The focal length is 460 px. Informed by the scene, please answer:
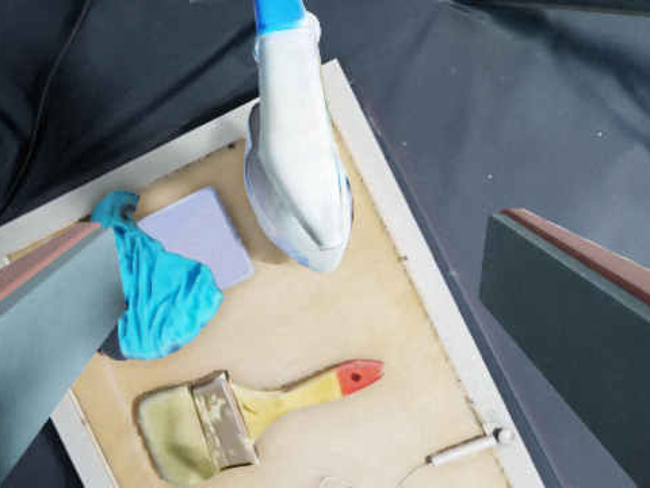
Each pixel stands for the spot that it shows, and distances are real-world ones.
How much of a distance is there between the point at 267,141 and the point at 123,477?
0.30 metres

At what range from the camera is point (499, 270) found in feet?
0.30

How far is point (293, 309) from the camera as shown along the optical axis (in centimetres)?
33.2

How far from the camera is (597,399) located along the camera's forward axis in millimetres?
64

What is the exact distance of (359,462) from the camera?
13.25 inches

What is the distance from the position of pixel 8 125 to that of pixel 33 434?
1.259 feet

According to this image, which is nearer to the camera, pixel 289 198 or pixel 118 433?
pixel 289 198

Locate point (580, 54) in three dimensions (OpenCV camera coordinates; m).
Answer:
(0.201, -0.150, 0.382)

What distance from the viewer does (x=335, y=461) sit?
0.34 metres

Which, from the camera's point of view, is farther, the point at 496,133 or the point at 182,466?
the point at 496,133

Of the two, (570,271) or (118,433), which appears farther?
(118,433)

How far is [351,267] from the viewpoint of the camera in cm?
33.4

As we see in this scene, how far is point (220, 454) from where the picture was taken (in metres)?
0.31

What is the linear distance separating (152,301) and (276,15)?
8.42 inches

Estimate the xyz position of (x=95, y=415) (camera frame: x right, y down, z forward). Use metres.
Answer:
(-0.170, 0.127, 0.325)

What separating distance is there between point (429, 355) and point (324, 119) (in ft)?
0.78

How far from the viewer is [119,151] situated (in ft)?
1.17
